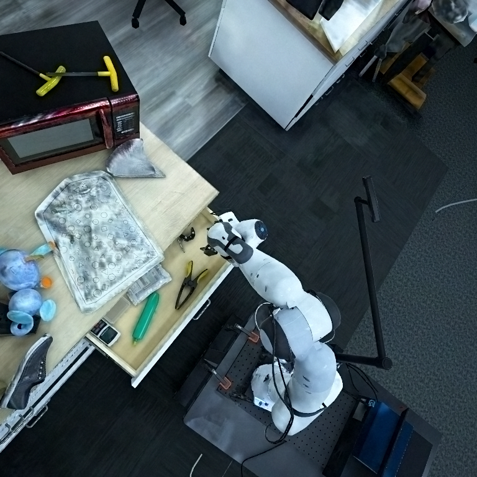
- The printed cloth near (90, 230) less wide than 22 centimeters?
- No
- Let me check the distance from the printed cloth near (90, 230) to the grey cloth near (133, 154). A rough figure will do.
- ~35 centimeters
- checking depth order, the grey shoe near (31, 368) or the printed cloth near (90, 230) nearer the camera?
- The grey shoe
